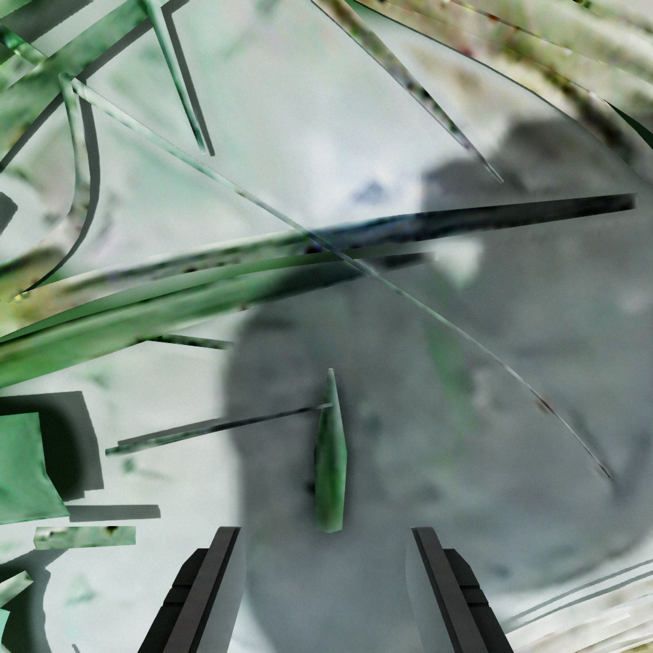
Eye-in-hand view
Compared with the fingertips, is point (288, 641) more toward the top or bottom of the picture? Bottom
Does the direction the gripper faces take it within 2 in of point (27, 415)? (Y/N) N
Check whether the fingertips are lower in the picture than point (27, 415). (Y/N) Y
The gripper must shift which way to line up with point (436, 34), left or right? Right
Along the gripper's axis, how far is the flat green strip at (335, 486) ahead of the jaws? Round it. 4 cm
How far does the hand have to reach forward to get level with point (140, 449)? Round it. 5 cm
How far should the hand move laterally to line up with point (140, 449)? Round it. 8 cm left
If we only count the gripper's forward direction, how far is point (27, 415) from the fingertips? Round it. 4 cm
